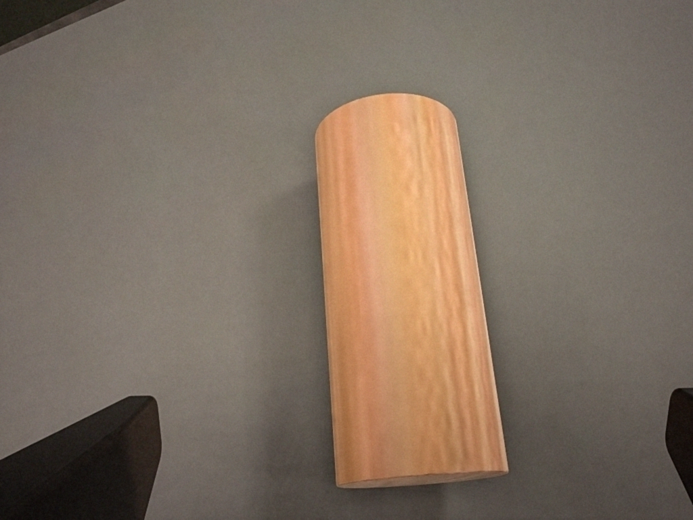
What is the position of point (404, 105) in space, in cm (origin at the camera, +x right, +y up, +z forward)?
(1.6, 4.3, 18.8)

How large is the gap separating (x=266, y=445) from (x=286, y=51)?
0.137 metres

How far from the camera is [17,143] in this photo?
0.214 metres

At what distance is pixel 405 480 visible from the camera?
0.166 metres

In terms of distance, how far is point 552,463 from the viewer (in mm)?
202

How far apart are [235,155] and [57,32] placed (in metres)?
0.075

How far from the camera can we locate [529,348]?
214 millimetres

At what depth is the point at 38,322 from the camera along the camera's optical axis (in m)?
0.195

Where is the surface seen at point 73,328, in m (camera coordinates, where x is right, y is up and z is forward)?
(-0.079, -0.020, 0.196)

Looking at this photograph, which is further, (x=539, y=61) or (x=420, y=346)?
(x=539, y=61)

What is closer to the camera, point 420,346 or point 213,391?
point 420,346

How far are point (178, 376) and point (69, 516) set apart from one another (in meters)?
0.119

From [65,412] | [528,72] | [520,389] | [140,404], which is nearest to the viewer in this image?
[140,404]

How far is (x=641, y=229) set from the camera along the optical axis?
0.237 meters

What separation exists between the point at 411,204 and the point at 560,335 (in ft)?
0.251

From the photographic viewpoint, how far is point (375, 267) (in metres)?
0.172

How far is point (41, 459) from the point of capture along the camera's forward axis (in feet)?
0.261

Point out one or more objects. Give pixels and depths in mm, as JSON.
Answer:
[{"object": "wooden cylinder", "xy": [435, 412], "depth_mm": 157}]
